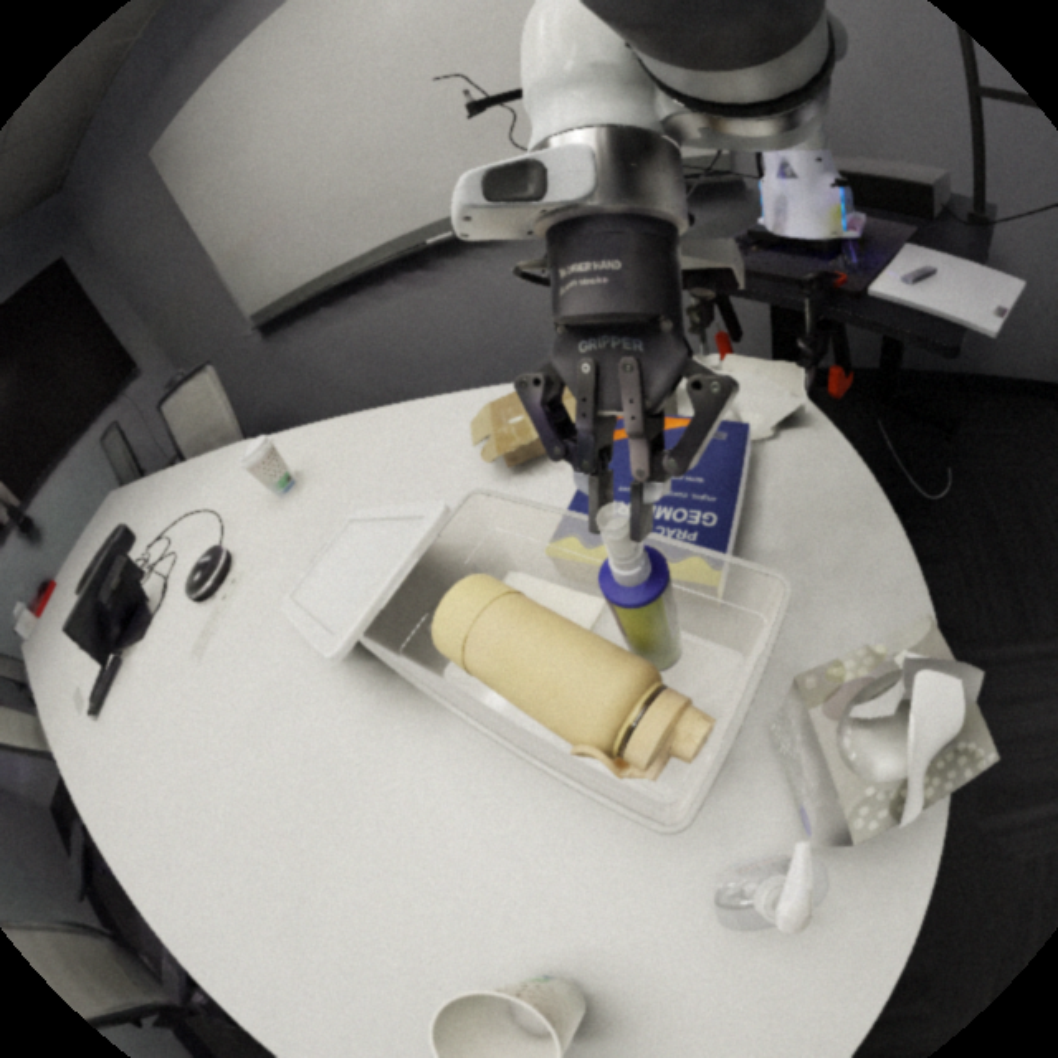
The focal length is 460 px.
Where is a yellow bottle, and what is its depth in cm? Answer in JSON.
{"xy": [506, 643], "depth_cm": 36.6}
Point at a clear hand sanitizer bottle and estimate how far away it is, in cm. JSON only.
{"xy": [749, 885], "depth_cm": 18.2}
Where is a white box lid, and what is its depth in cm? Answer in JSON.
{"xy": [323, 600], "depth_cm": 51.7}
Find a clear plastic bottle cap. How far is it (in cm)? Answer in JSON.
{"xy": [615, 521], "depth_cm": 26.4}
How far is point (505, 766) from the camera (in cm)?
38.8
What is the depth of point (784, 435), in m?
0.524
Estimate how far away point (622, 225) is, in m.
0.182
